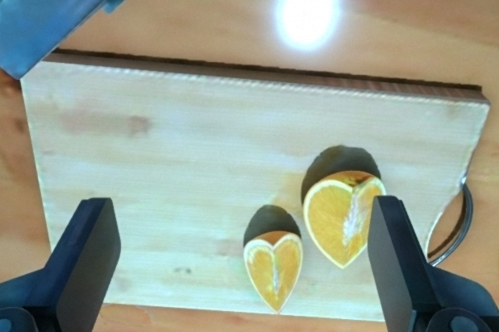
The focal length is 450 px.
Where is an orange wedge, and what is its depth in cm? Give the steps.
Location: (269, 257)
Endpoints: (250, 281), (302, 264)
Span in the image = √((302 − 250)² + (281 − 264)²) = 55 px
Physical span ≈ 4.5 cm
Distance = focal length × physical span / span in the image = 450 × 4.5 / 55 = 36.8 cm
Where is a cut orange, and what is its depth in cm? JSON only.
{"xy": [348, 214], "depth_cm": 31.8}
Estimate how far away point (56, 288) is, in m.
0.097
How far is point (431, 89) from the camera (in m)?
0.326
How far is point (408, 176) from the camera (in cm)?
35.1
